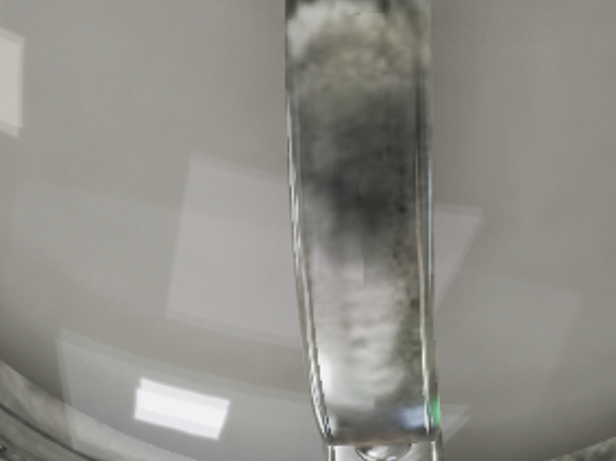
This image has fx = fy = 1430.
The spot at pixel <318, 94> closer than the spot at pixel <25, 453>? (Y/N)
Y
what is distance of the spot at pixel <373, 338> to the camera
About 158 mm
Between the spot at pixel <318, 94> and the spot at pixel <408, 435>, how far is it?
About 49 mm
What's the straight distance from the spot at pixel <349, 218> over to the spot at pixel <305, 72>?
About 16 mm
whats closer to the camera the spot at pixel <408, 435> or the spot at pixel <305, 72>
The spot at pixel <305, 72>
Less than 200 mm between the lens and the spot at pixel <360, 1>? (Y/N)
Y
